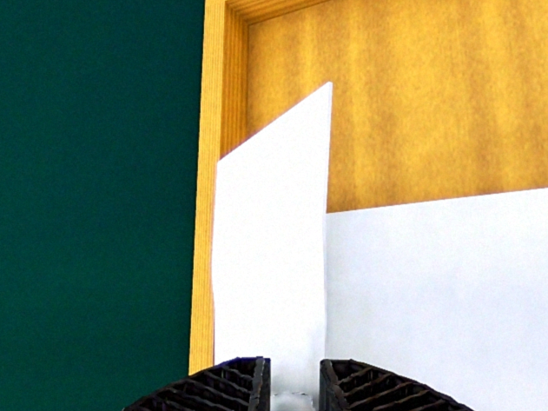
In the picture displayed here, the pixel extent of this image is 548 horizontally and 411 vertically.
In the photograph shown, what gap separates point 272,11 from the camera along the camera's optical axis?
26.9cm

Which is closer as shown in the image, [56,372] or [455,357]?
[455,357]

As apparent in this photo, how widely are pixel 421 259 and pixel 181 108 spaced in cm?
12.0

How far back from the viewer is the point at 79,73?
32.6 cm

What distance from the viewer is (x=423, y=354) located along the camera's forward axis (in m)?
0.205

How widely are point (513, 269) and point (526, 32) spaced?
72mm

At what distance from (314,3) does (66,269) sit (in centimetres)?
13.6

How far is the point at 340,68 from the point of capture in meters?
0.251

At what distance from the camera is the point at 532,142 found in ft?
0.695

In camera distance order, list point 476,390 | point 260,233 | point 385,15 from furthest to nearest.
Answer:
1. point 385,15
2. point 476,390
3. point 260,233

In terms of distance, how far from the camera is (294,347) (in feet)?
0.490

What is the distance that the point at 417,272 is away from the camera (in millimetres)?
213

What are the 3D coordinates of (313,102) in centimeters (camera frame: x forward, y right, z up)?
(16.6, 0.9, 2.2)

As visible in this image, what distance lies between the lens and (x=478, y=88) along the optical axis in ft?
0.738

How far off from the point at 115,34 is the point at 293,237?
0.641 ft

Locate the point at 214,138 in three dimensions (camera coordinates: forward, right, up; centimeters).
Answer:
(24.5, -1.9, 2.1)

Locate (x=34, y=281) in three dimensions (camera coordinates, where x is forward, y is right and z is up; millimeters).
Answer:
(299, -94, -30)

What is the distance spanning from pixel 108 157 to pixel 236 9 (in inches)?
3.15

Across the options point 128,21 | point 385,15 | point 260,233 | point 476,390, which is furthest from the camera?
point 128,21

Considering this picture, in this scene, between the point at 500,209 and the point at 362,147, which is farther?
the point at 362,147

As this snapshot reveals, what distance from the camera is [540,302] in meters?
0.195

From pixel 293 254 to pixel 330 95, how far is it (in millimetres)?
35

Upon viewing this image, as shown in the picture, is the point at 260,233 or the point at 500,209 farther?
the point at 500,209
